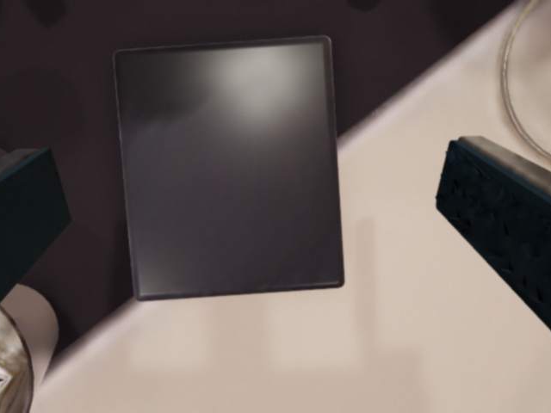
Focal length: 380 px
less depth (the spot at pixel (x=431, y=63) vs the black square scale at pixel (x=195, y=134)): the black square scale at pixel (x=195, y=134)
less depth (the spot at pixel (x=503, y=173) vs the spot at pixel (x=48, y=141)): the spot at pixel (x=503, y=173)
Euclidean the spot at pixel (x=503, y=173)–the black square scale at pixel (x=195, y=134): 10.8 centimeters
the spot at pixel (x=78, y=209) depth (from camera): 16.4 centimeters
